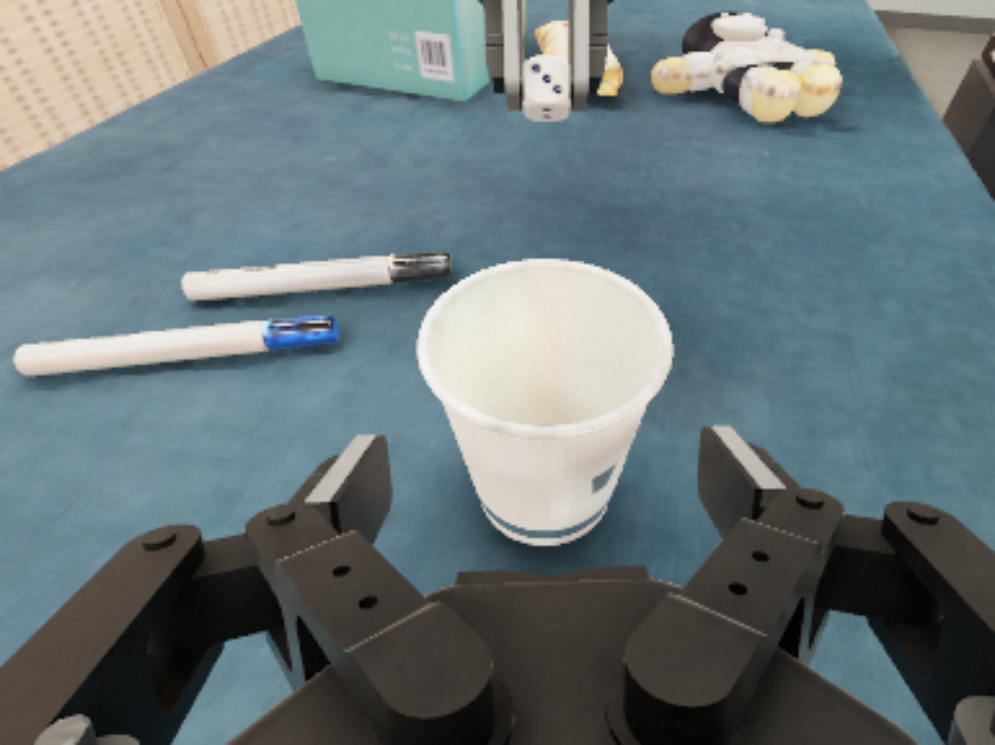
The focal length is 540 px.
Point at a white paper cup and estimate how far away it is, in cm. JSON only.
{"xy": [544, 347], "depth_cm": 21.1}
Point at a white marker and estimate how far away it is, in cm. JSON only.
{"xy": [24, 360], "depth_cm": 24.9}
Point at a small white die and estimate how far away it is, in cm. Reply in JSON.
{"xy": [554, 97], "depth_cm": 19.9}
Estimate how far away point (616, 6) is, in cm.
75.1
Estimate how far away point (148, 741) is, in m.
0.08
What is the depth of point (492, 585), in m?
0.08
